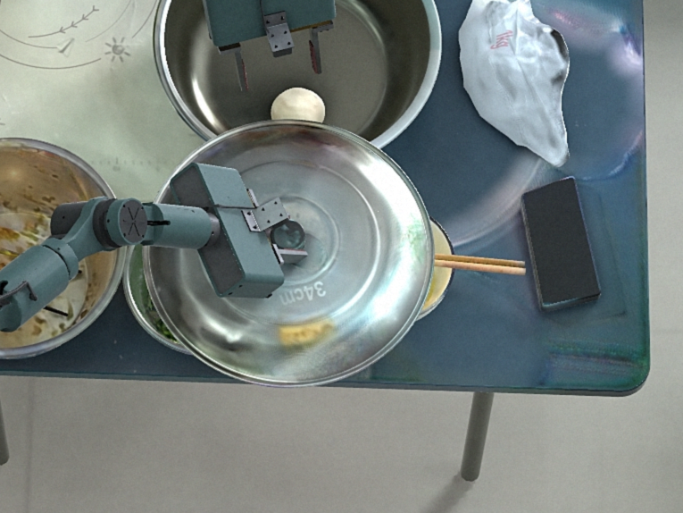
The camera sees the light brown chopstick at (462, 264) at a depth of 4.37 m.
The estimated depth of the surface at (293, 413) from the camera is 5.22 m.
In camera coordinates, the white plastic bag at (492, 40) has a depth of 4.52 m.
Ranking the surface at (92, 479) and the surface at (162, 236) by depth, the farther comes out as the surface at (92, 479).
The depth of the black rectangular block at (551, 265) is 4.45 m.
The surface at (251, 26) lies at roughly 4.41 m from the camera.
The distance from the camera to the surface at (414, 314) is 4.24 m.
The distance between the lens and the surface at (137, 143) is 4.51 m.
